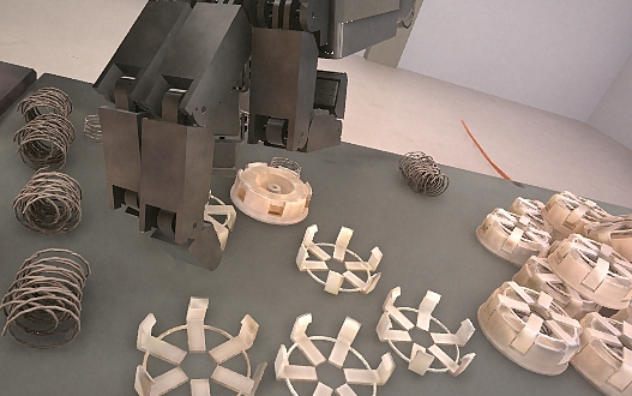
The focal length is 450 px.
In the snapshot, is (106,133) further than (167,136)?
Yes

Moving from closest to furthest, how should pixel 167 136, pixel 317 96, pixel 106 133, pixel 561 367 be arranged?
pixel 167 136 < pixel 106 133 < pixel 317 96 < pixel 561 367

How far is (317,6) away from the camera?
7.98 inches

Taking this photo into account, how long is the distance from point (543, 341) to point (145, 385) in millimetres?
240

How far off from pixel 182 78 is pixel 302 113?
0.06 metres

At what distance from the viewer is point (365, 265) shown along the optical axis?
0.33 metres

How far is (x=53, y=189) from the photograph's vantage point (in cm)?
24.9

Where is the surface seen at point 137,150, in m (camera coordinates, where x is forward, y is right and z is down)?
(0.204, -0.082, -0.022)

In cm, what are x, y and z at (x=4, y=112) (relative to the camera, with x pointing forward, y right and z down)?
(37.2, -26.0, -7.1)

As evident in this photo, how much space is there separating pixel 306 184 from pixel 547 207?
25.8 cm

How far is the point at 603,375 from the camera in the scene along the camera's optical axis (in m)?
0.29

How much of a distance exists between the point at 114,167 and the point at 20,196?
72mm

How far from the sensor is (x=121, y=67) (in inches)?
8.15

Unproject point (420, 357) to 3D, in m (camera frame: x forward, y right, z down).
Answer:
(0.247, 0.058, 0.088)

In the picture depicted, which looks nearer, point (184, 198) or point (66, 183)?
point (184, 198)

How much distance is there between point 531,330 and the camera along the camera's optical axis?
0.28 m

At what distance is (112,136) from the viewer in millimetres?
209

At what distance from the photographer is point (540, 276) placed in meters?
0.34

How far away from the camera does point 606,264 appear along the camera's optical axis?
33.9 cm

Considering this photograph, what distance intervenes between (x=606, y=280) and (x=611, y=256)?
0.04 metres

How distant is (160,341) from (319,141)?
129 mm

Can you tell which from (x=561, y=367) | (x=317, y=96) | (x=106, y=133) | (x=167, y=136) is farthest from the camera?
(x=561, y=367)
